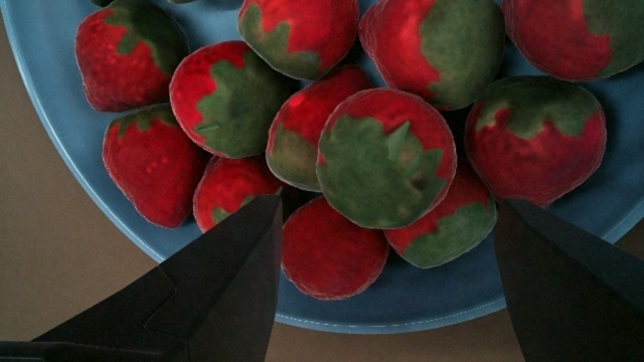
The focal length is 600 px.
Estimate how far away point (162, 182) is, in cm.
17.4
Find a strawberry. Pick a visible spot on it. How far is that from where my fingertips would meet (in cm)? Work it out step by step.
Where the fingertips would meet: pixel (388, 223), depth ~ 11.1 cm
Strawberry: pixel (383, 131), depth ~ 12.3 cm
Ahead = object depth - fingertip depth = 12.3 - 11.1 = 1.2 cm
Right of the fingertips ~ 0.0 cm
Down from the fingertips ~ -1.8 cm
Distance = sqrt(ahead**2 + right**2 + down**2) = sqrt(1.2**2 + 0.0**2 + (-1.8)**2) = 2.2 cm
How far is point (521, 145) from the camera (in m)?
0.13
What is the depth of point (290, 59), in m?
0.15
